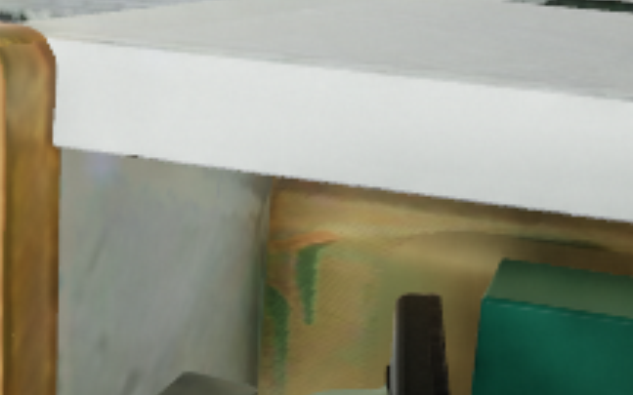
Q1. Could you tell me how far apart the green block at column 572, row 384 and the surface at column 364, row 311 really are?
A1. Approx. 0.047 meters

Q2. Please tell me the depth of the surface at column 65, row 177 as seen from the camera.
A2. Approx. 0.134 meters

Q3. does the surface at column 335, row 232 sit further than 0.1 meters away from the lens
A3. Yes

